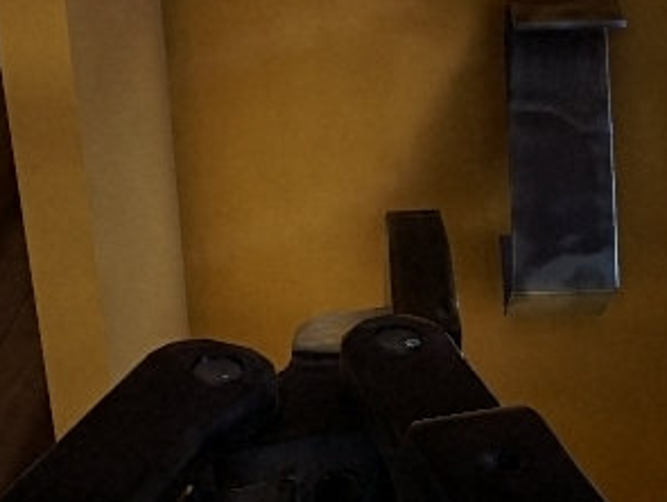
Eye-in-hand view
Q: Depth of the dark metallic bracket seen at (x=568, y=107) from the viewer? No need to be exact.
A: 0.29 metres
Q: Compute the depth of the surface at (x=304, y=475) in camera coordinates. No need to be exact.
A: 0.12 metres
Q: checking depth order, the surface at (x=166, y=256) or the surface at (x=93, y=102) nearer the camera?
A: The surface at (x=93, y=102)
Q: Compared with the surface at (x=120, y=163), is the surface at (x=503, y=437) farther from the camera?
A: No
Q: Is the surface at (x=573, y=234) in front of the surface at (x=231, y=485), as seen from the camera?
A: No
